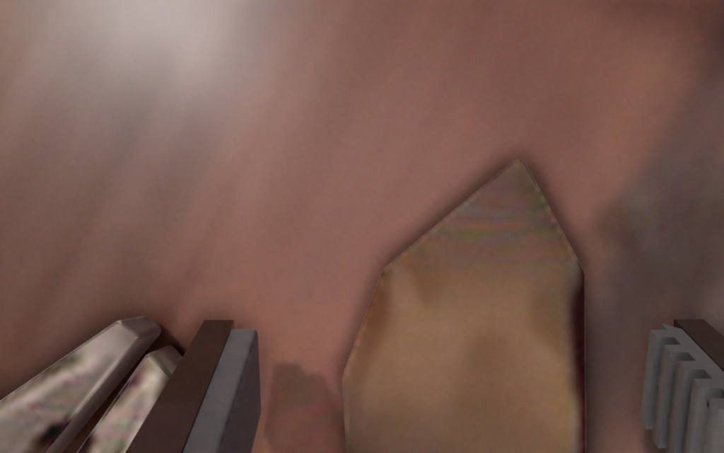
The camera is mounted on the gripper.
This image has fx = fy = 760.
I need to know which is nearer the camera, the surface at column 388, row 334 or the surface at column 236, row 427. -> the surface at column 236, row 427
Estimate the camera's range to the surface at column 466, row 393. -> about 106 mm
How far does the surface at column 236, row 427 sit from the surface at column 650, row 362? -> about 49 mm
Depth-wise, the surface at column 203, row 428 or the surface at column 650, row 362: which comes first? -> the surface at column 203, row 428
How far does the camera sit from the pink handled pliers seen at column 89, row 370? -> about 97 mm
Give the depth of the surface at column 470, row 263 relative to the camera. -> about 107 mm
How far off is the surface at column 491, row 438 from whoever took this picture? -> about 106 mm
